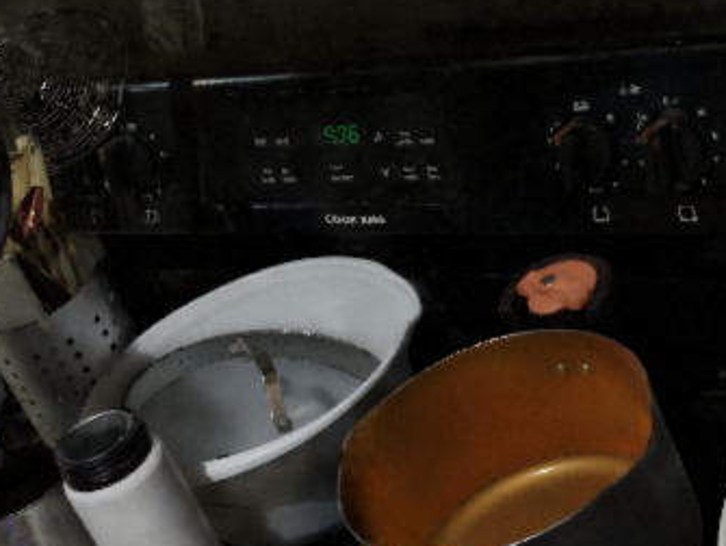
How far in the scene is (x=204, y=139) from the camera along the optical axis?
5.118 feet

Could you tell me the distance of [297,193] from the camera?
151.4cm

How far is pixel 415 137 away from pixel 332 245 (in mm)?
202

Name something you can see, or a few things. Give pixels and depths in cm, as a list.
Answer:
- pot (577, 536): 112.7 cm
- white bottle (124, 518): 124.5 cm

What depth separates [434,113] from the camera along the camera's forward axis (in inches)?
55.08

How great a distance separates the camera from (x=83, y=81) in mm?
1642

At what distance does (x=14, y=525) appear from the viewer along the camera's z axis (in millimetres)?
1268

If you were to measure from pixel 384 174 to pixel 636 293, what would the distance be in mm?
223

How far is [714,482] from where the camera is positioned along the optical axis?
4.300ft

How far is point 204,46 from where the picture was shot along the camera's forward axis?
65.50 inches

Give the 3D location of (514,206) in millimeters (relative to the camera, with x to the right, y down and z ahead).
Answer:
(116, -51, 1382)

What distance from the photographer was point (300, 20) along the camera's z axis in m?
1.58

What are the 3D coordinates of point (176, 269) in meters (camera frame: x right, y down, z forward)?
(-0.175, -0.003, 1.702)
